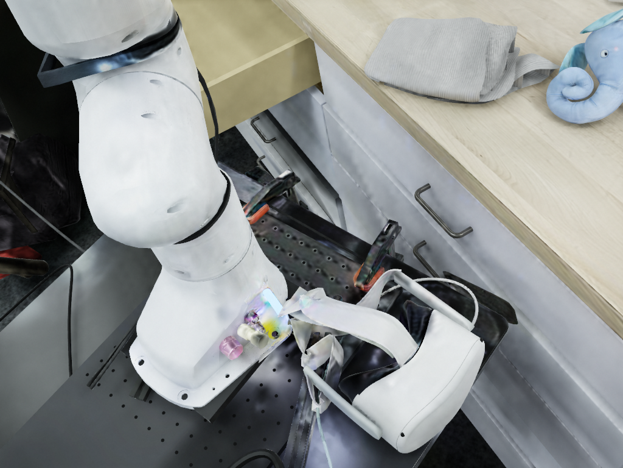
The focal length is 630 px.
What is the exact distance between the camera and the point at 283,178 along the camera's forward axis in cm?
95.0

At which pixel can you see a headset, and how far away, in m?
(437,348), 0.704 m

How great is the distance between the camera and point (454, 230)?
96.3cm

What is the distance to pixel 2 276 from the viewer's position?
6.480ft

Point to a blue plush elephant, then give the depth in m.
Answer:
[606, 101], 0.782 m

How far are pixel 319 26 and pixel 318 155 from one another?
1.387 ft

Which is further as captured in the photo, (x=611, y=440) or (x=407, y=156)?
(x=407, y=156)

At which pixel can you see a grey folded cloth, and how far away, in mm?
(457,66), 883 mm

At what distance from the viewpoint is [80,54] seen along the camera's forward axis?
0.451 meters

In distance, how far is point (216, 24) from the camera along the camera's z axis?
137.3 cm

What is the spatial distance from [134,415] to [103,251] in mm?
294

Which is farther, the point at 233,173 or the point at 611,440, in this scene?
the point at 233,173

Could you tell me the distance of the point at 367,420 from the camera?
2.259ft

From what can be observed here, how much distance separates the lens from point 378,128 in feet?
3.388

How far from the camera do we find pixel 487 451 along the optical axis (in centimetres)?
143.3

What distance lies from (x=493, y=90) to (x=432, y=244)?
290mm

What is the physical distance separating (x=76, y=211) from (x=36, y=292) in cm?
28.8

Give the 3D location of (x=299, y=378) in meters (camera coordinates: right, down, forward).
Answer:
(-0.015, 0.183, 0.794)

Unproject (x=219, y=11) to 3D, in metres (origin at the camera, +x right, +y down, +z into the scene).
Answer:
(-0.206, -0.497, 1.402)

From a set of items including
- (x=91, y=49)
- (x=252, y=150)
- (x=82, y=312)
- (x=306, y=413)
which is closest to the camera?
(x=91, y=49)
